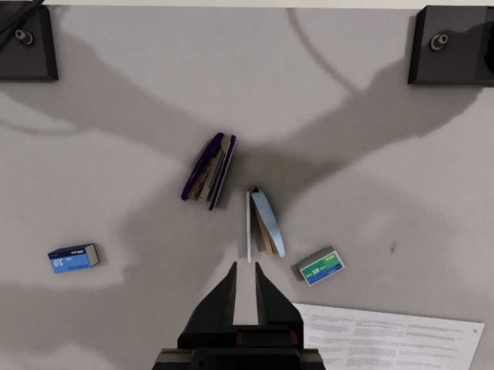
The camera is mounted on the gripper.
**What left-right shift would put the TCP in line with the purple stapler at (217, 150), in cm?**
Probably 3.4 centimetres left.

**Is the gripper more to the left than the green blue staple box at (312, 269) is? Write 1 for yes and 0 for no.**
1

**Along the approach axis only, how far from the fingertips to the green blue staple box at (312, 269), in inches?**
Something like 1.7 inches.

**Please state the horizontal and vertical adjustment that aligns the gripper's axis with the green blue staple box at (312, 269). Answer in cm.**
It's 8.6 centimetres right and 1.6 centimetres down.

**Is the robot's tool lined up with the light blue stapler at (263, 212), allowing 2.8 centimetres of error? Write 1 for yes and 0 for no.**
0

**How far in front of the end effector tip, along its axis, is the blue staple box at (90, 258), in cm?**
Close to 4.4 centimetres.

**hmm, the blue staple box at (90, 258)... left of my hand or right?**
Left.

